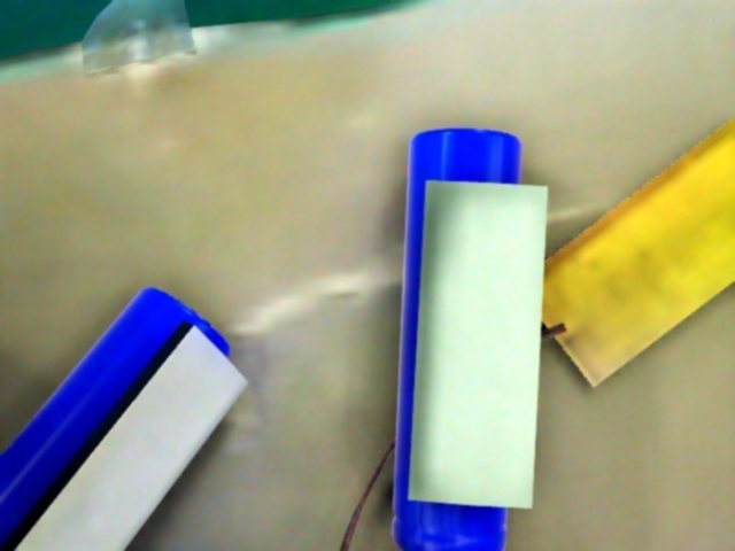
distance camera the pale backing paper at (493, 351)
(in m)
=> It's 0.123 meters away.
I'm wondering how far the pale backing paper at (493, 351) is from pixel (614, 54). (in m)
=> About 0.062 meters.
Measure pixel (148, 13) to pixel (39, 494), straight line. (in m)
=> ~0.086 meters
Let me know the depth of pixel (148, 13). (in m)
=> Pixel (148, 13) sits about 0.150 meters away.
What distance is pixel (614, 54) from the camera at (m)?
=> Maybe 0.146 meters.
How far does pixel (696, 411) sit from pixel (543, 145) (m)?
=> I'd say 0.054 meters.
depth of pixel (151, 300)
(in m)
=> I'd say 0.131 meters.
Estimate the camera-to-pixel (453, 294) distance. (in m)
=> Around 0.124 meters.
